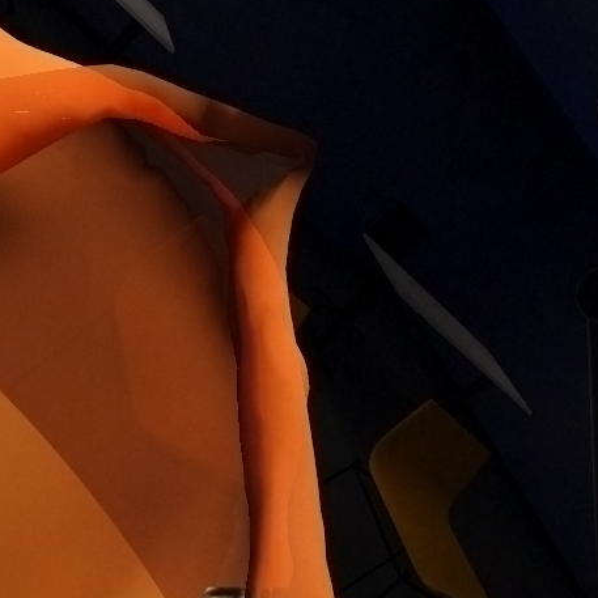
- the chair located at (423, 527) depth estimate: 1.98m
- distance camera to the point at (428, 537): 1.96m
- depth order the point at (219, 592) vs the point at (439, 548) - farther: The point at (439, 548)
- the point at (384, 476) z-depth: 1.95m
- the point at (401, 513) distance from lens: 1.88m
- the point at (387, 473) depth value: 1.97m
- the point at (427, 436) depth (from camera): 2.01m
